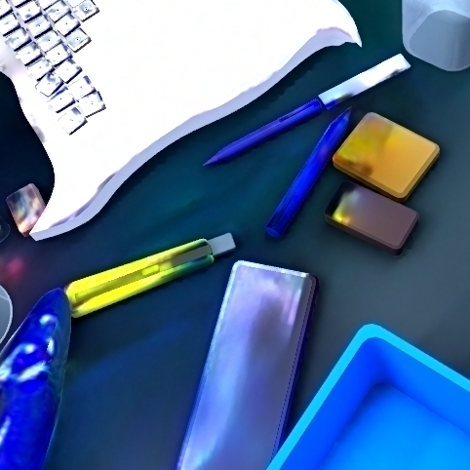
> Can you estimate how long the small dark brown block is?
The overall length of the small dark brown block works out to 6.8 centimetres.
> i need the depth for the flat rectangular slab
The flat rectangular slab is at a depth of 60.2 centimetres.
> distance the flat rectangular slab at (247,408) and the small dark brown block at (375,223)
The 3D distance between the flat rectangular slab at (247,408) and the small dark brown block at (375,223) comes to 17.5 centimetres.
